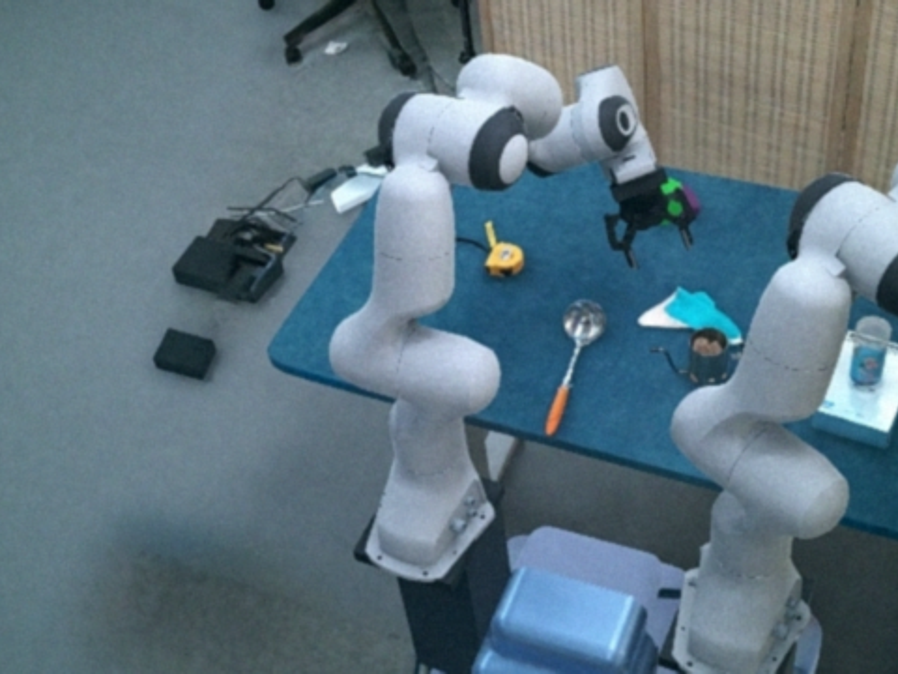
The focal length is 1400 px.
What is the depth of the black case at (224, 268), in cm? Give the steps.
True span ≈ 27.8 cm
Edges: (179, 257), (274, 282)
Span in the image = √((274 - 179)² + (282 - 257)²) = 98 px
Distance = focal length × true span / span in the image = 1400 × 27.8 / 98 = 397.1 cm
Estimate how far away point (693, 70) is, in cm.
323.3
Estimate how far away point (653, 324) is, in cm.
246.1
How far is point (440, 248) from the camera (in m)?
1.866
